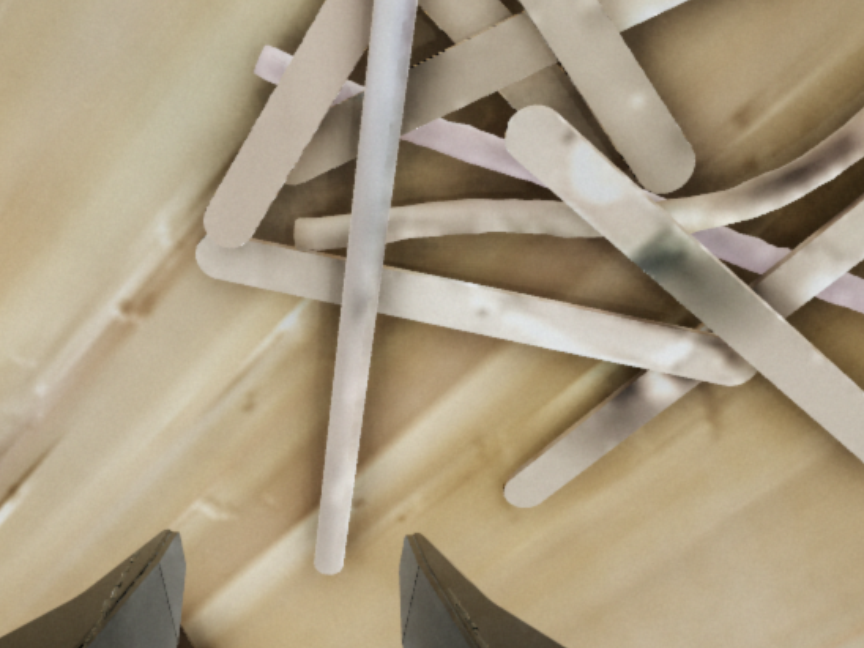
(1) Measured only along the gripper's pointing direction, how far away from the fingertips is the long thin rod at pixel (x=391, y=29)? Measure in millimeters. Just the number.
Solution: 54
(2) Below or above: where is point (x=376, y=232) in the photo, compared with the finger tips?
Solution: Above.
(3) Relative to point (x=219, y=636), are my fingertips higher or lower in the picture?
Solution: Higher.
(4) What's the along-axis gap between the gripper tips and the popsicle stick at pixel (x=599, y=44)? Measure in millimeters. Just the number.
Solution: 57
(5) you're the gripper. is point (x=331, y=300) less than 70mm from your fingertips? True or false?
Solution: True.
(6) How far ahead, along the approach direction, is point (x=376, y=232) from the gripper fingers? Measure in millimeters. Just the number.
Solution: 47
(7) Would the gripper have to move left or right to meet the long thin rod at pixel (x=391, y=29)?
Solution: right
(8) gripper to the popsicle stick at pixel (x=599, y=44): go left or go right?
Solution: right
